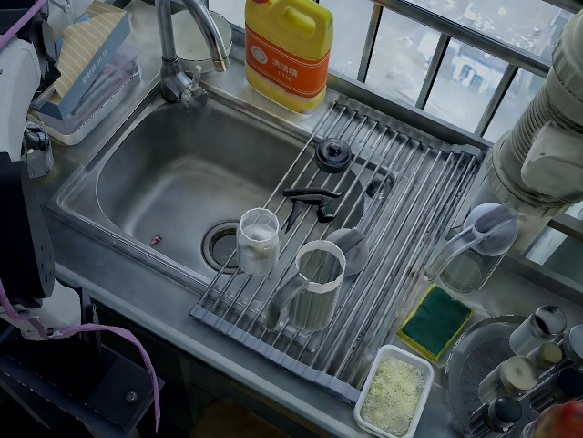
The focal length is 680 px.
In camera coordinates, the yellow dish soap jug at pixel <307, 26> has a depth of 1.038 meters.
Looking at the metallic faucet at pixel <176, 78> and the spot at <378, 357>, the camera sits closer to the spot at <378, 357>.
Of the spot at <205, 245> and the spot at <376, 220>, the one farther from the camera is the spot at <205, 245>.
